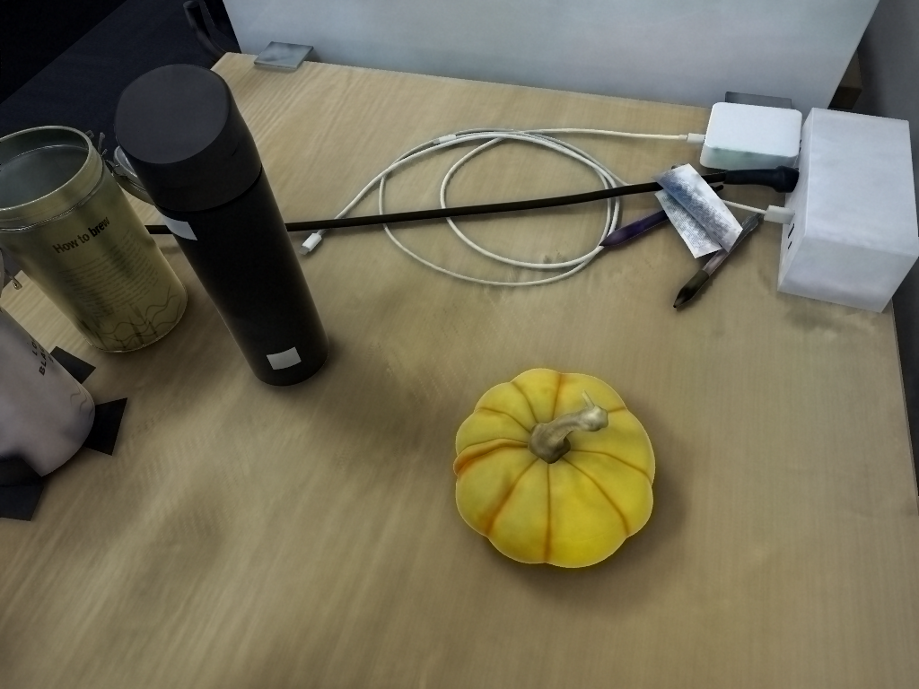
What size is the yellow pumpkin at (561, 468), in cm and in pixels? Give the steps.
Actual size ≈ 11.9 cm
Edge pixels: (456, 458), (654, 477)
Apparent size = √((654 - 456)² + (477 - 458)²) = 199 px
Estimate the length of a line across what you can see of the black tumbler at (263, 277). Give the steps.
Actual size ≈ 6.1 cm
Edge pixels: (210, 297), (299, 264)
Apparent size = √((299 - 210)² + (297 - 264)²) = 95 px
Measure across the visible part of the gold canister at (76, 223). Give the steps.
Actual size ≈ 17.5 cm
Edge pixels: (40, 126), (124, 351)
Apparent size = √((124 - 40)² + (351 - 126)²) = 240 px
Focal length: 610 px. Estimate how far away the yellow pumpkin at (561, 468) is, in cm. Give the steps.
Depth = focal length · actual size / apparent size = 610 · 11.9 / 199 = 36.5 cm
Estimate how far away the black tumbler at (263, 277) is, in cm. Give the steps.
Depth = focal length · actual size / apparent size = 610 · 6.1 / 95 = 39.2 cm
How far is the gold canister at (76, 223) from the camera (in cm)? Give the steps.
Depth = focal length · actual size / apparent size = 610 · 17.5 / 240 = 44.5 cm
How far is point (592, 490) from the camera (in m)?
0.344
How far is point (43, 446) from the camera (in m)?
0.425
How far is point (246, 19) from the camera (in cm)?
76.7
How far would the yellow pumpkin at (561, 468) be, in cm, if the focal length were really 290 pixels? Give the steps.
Depth = focal length · actual size / apparent size = 290 · 11.9 / 199 = 17.3 cm
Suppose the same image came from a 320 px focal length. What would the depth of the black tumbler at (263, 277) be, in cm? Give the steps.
Depth = focal length · actual size / apparent size = 320 · 6.1 / 95 = 20.5 cm
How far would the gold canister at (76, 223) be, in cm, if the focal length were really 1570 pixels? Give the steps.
Depth = focal length · actual size / apparent size = 1570 · 17.5 / 240 = 114.5 cm
